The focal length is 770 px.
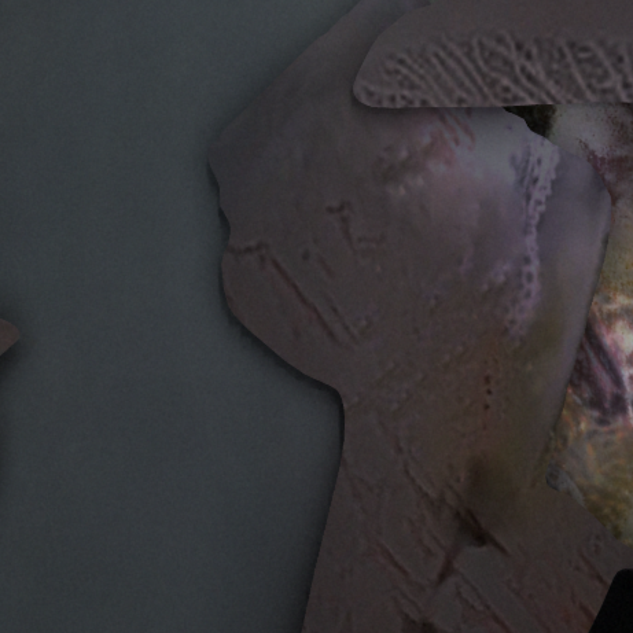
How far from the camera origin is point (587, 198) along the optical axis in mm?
238

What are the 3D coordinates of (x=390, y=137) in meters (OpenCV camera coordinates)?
(0.022, -0.054, 0.238)

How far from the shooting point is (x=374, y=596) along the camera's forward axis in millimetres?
214

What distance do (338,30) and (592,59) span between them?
78 millimetres

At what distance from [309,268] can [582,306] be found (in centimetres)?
8.2

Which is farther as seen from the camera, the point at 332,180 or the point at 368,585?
the point at 332,180

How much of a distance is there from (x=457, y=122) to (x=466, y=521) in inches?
4.69

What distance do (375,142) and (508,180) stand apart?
4.2 centimetres

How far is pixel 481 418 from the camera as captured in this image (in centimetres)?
22.5

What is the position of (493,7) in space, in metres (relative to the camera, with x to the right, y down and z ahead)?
(0.053, -0.093, 0.240)

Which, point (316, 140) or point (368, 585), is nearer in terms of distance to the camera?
point (368, 585)

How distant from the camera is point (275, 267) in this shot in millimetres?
229

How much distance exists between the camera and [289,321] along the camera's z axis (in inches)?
8.90

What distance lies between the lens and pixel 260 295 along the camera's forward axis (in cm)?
22.7

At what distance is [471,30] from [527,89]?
0.025 meters

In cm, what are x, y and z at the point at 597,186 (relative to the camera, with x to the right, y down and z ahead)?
(8.5, -3.9, 23.9)

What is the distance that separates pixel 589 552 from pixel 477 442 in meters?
0.044

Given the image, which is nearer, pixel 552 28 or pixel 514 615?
pixel 514 615

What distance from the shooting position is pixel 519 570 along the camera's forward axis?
21.8cm

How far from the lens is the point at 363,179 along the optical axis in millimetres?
235

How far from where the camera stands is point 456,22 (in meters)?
0.238
